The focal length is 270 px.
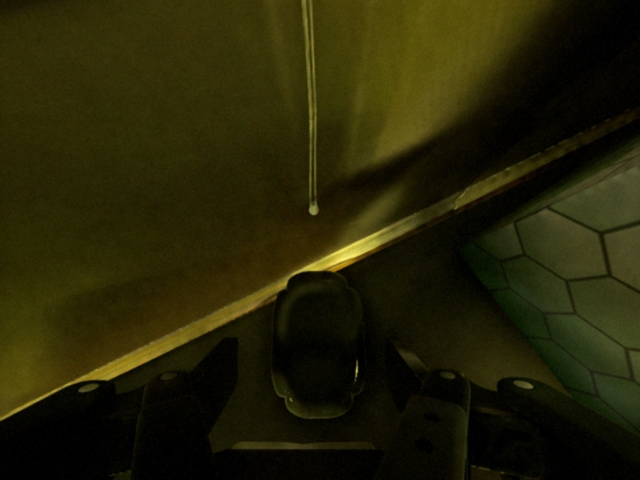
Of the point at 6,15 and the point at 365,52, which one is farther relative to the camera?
the point at 365,52

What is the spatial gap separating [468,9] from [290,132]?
0.466 ft

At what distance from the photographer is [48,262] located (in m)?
0.212

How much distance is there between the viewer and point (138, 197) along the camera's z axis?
195mm

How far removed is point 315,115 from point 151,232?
17.6 centimetres

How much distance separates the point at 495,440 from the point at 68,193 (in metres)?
0.232

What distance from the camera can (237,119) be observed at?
0.173 m

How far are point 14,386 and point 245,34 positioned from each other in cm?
68.8

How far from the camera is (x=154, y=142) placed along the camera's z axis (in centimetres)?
15.9

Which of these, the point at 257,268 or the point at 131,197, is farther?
the point at 257,268

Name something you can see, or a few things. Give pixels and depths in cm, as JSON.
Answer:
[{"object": "small dark container", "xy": [326, 329], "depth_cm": 12.9}, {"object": "blind pull cord", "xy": [306, 33], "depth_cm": 12.1}]

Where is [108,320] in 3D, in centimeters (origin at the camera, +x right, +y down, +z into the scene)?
(-30.4, 11.6, 39.2)

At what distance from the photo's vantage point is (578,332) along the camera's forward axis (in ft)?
0.370

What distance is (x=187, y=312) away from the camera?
56.7 cm

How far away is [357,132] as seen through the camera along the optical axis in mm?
250

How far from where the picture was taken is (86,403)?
0.225ft

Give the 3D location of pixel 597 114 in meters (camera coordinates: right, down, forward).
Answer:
(0.719, -0.325, 0.707)
